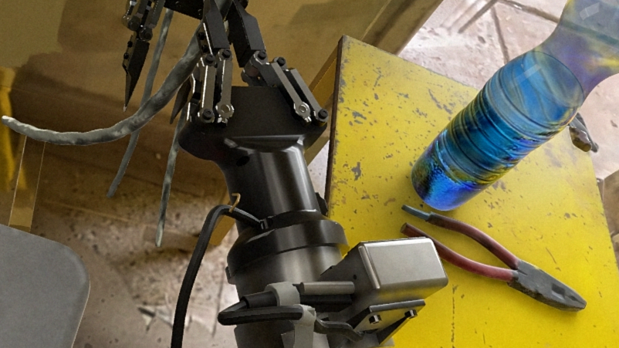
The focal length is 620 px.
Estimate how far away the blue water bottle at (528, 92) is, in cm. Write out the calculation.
Actual span ≈ 7.7 cm
Endpoints: (501, 66), (564, 128)
Span in the image = √((564 − 501)² + (128 − 66)²) = 88 px
Depth = focal length × actual span / span in the image = 620 × 7.7 / 88 = 54.2 cm
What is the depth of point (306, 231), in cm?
32.4
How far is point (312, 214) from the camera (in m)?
0.336
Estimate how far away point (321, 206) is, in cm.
35.6
